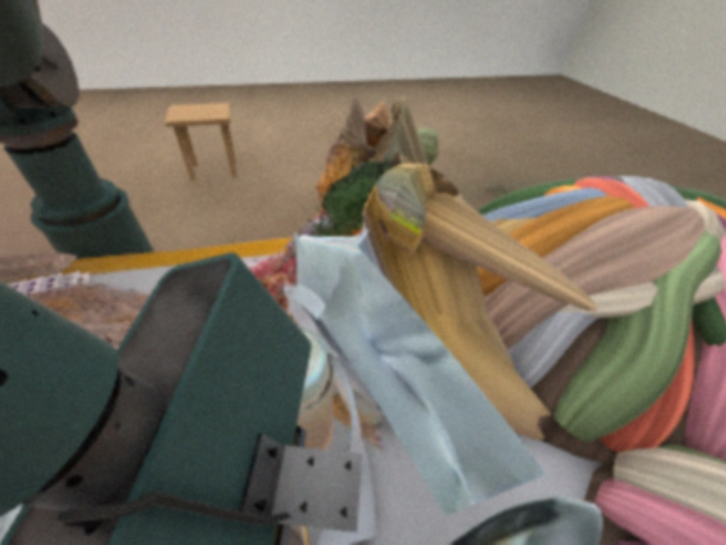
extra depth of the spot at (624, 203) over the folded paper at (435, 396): 210 mm
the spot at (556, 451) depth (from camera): 405 mm
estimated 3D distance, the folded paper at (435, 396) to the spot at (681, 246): 346 mm
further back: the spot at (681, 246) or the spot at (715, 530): the spot at (681, 246)
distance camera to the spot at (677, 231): 378 mm
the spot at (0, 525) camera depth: 309 mm
